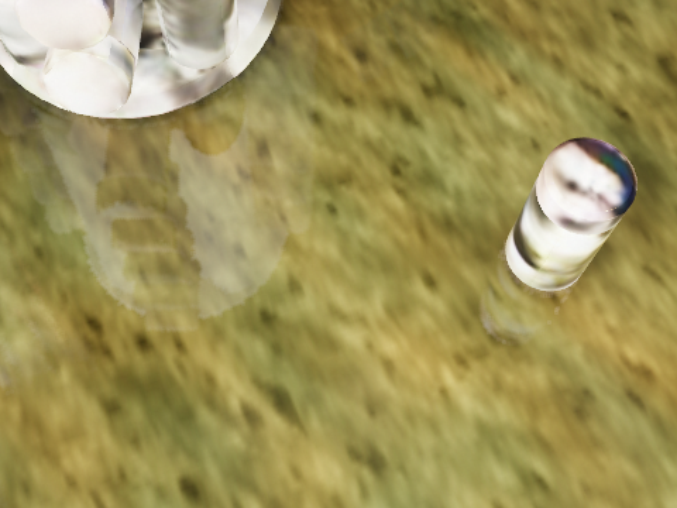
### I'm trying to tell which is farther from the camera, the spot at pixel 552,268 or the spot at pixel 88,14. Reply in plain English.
As for the spot at pixel 552,268 and the spot at pixel 88,14, the farther away is the spot at pixel 552,268.

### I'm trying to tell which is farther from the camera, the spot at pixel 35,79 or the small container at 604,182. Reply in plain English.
As for the spot at pixel 35,79 and the small container at 604,182, the farther away is the spot at pixel 35,79.

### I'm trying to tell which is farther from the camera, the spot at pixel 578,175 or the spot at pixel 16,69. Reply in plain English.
As for the spot at pixel 578,175 and the spot at pixel 16,69, the farther away is the spot at pixel 16,69.

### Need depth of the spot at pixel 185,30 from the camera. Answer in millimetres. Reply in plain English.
The camera sees the spot at pixel 185,30 at a depth of 541 mm.

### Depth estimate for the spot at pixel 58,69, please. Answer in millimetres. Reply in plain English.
Seen from the camera, the spot at pixel 58,69 lies at a depth of 495 mm.

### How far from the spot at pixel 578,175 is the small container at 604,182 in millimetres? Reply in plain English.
Taking depth into account, the small container at 604,182 and the spot at pixel 578,175 are 12 mm apart.

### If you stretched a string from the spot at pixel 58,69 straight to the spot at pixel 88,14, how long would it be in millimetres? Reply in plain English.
The spot at pixel 58,69 and the spot at pixel 88,14 are 53 mm apart.

